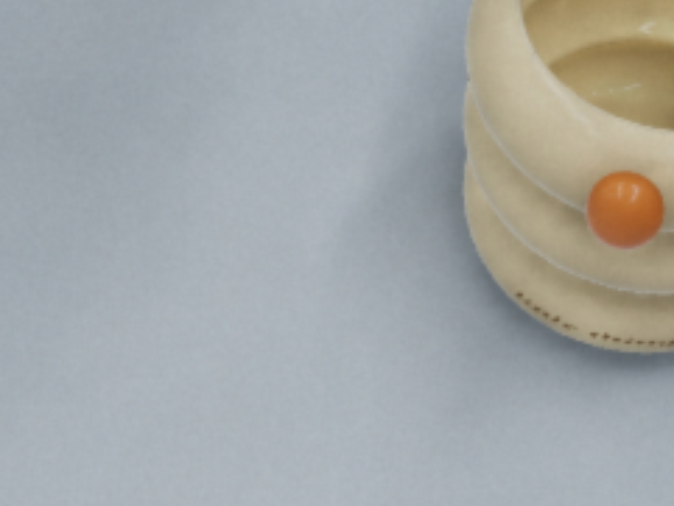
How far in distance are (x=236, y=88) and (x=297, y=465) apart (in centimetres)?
13.3

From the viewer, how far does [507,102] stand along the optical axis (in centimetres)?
35.1

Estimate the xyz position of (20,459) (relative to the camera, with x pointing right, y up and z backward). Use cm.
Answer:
(-8.8, -5.8, -40.8)

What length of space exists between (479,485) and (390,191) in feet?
0.327

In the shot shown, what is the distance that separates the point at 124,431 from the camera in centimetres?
41.0

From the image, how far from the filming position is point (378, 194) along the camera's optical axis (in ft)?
1.467

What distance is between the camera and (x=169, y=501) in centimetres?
39.9

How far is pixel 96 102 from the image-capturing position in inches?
18.53

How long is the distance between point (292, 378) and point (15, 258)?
0.094 metres

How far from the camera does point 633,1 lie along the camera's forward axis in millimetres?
430

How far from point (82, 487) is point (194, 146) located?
0.117 metres

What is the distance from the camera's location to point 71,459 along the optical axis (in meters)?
0.407

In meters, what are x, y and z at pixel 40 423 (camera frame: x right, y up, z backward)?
(-0.084, -0.048, -0.413)

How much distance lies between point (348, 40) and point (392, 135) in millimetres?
41

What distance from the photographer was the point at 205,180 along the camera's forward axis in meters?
0.453

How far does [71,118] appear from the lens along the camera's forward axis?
0.468 metres

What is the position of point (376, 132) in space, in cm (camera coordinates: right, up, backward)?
(1.2, 3.8, -45.9)
